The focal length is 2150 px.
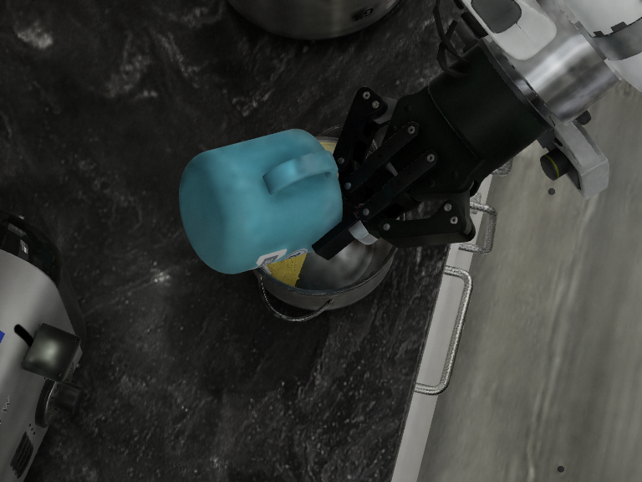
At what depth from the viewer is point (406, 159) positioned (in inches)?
56.46

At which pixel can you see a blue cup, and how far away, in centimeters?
[292, 207], 141.9 centimeters

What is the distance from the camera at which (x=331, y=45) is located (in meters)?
1.633

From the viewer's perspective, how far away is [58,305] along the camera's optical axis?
4.675 feet

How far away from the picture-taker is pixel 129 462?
151.7 cm

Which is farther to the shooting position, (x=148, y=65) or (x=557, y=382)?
(x=557, y=382)

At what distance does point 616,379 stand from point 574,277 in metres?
0.130

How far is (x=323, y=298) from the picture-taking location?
1517 millimetres

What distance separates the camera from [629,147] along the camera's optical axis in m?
2.540

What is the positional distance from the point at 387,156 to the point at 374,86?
19.6 cm

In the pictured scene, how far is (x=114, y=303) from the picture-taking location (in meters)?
1.560

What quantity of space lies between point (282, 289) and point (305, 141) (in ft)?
0.421

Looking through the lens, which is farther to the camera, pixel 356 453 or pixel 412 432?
pixel 412 432

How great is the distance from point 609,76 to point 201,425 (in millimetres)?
385

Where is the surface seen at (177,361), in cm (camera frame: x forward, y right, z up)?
(154.4, -10.3, -8.6)

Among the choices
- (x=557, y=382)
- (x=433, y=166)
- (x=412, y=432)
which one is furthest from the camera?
(x=557, y=382)

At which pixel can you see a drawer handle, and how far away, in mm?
[466,298], 1691 mm

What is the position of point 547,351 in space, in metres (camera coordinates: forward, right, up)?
(2.450, 0.258, -0.126)

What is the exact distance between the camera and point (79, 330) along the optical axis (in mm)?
1506
